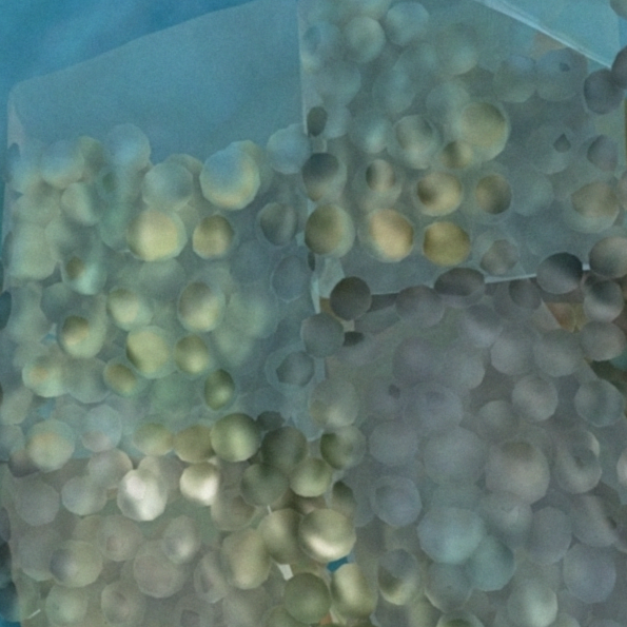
[request] Give me the range from the camera to the sealed pea bag located at (167, 165).
(A) 113 millimetres
(B) 168 millimetres
[reply] (B) 168 millimetres
[request] From the camera's point of view, which is nearer: pixel (559, 313) or pixel (431, 311)?
(A) pixel (431, 311)
(B) pixel (559, 313)
[reply] (A) pixel (431, 311)
[request] Determine the distance from the sealed pea bag located at (167, 165) to pixel (604, 274).
(A) 109 millimetres
(B) 59 millimetres
[reply] (B) 59 millimetres
[request] is pixel (155, 249) further away than 300 millimetres from cam
(A) Yes
(B) No
[reply] (B) No
[request] How much distance lies between pixel (559, 313) and pixel (271, 539), point to point?
(A) 170 millimetres
(B) 113 millimetres
(C) 50 millimetres
(D) 75 millimetres
[reply] (D) 75 millimetres
[request] At what distance from the camera does pixel (604, 274) appear?
(A) 34 millimetres
(B) 99 millimetres
(C) 170 millimetres
(D) 58 millimetres
[reply] (C) 170 millimetres
[request] Give me the depth of pixel (598, 296).
(A) 167 millimetres
(B) 236 millimetres
(C) 332 millimetres
[reply] (A) 167 millimetres
[request] Please report the distance between the lens and pixel (271, 539).
(A) 160 millimetres
(B) 112 millimetres
(C) 230 millimetres
[reply] (A) 160 millimetres
